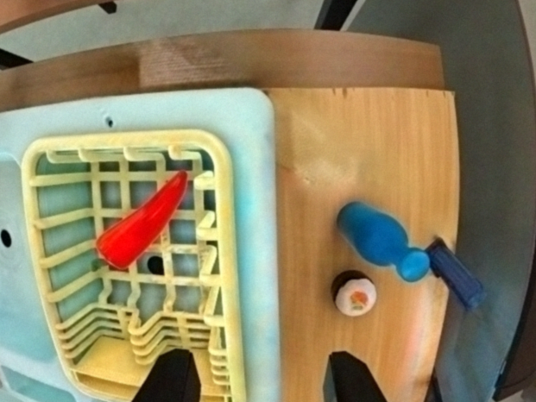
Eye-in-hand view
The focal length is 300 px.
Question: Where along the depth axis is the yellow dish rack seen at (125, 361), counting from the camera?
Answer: Roughly 163 mm

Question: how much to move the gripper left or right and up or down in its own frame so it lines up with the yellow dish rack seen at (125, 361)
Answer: 98 mm to the left and 83 mm down

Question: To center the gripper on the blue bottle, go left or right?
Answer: Right

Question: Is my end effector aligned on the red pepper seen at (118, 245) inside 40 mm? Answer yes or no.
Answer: No

